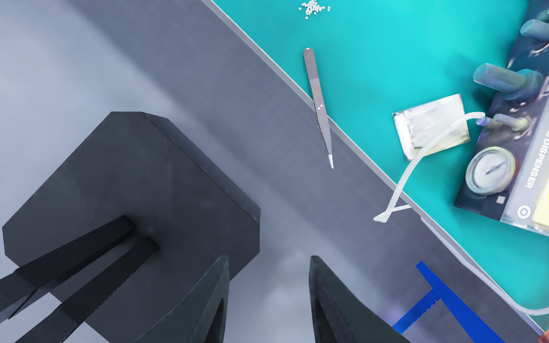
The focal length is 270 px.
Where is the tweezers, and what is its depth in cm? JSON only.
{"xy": [314, 76], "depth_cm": 26.2}
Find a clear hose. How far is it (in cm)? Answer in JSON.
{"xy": [427, 148], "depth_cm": 25.5}
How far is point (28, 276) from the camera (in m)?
0.462
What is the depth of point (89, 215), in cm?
80.1
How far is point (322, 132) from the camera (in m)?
0.264
